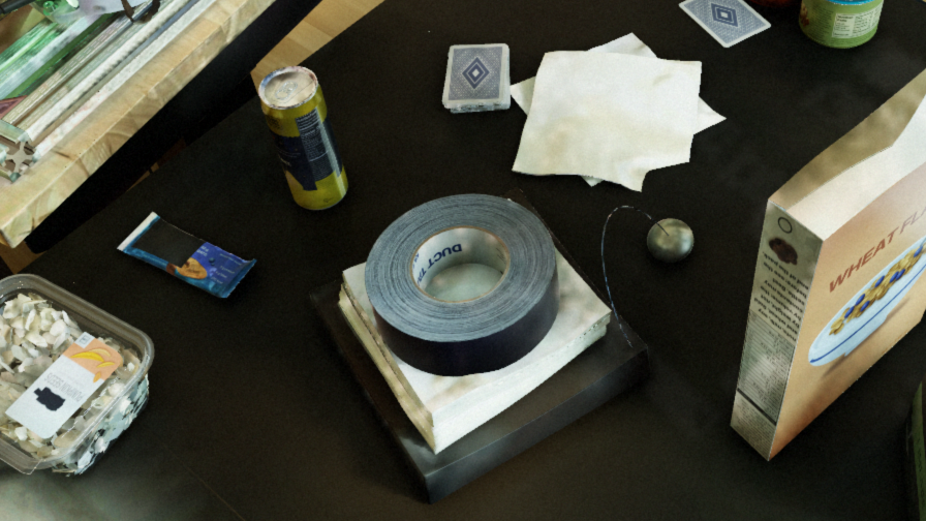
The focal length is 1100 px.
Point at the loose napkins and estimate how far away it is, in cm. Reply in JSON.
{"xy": [577, 124], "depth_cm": 111.2}
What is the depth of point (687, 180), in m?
1.074
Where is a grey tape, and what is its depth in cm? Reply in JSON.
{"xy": [505, 335], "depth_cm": 83.8}
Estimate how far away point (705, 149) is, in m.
1.097
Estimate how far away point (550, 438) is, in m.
0.910
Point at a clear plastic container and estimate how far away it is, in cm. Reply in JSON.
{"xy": [52, 378], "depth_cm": 90.3}
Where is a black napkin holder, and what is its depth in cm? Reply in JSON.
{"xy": [607, 372], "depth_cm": 90.2}
